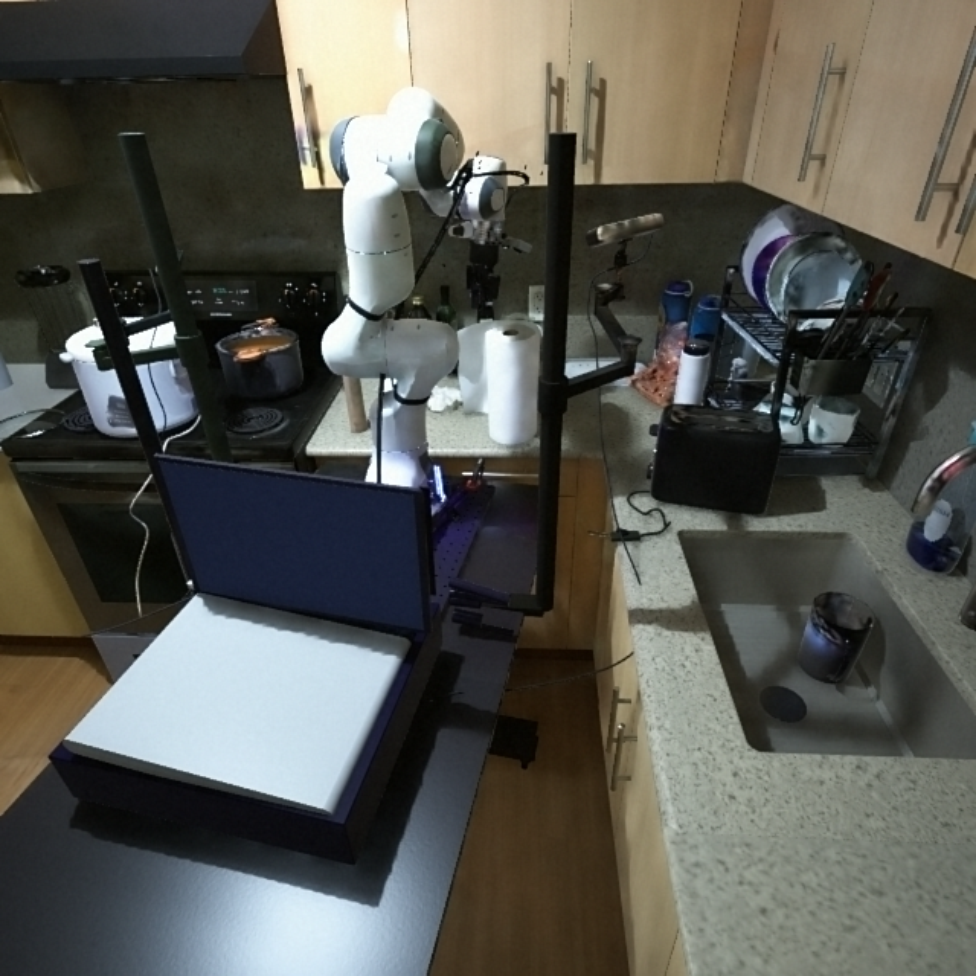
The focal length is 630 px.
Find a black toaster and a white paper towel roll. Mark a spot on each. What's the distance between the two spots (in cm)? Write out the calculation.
Black toaster: at (714, 455), depth ~ 130.8 cm
White paper towel roll: at (491, 345), depth ~ 153.4 cm
Difference across the image ~ 53.8 cm
Depth difference = 153.4 - 130.8 = 22.6 cm
Total distance = sqrt(difference across the image**2 + depth difference**2) = sqrt(53.8**2 + 22.6**2) = 58.4 cm
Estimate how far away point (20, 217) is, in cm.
197.8
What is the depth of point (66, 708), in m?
2.04
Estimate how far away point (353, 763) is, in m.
0.77
